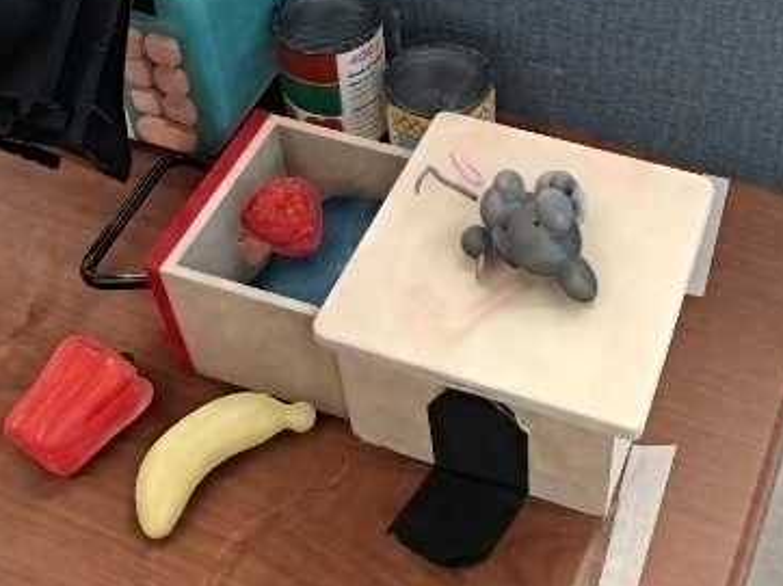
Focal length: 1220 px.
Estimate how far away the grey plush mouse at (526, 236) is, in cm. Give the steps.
Physical size ≈ 5.7 cm
Opposite edges: (461, 236), (581, 236)
Size in the image = 581 − 461 = 120 px
Depth = focal length × physical size ÷ size in the image = 1220 × 5.7 ÷ 120 = 58.0 cm
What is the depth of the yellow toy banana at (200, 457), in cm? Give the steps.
Physical size ≈ 8.2 cm
Opposite edges: (136, 505), (277, 400)
Size in the image = √((277 − 136)² + (505 − 400)²) = 176 px
Depth = focal length × physical size ÷ size in the image = 1220 × 8.2 ÷ 176 = 56.8 cm
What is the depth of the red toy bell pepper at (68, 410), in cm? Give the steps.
Physical size ≈ 6.7 cm
Opposite edges: (26, 453), (127, 352)
Size in the image = √((127 − 26)² + (453 − 352)²) = 143 px
Depth = focal length × physical size ÷ size in the image = 1220 × 6.7 ÷ 143 = 57.2 cm
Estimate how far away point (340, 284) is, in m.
0.555
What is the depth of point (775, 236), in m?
0.718
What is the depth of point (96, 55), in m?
0.552
